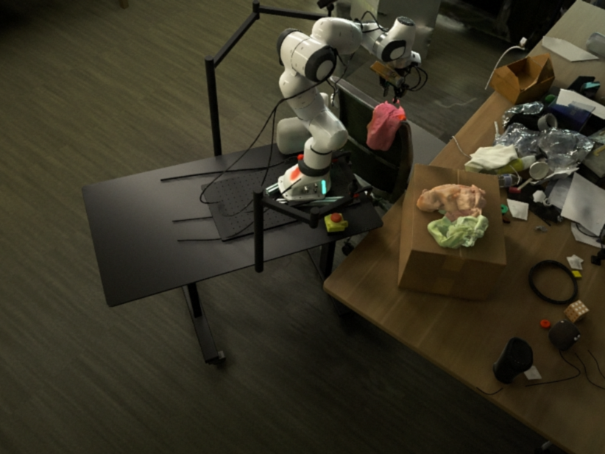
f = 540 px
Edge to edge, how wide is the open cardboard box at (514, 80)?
~0.33 metres
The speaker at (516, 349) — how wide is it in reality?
~0.11 metres
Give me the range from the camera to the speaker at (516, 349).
~1.85 metres
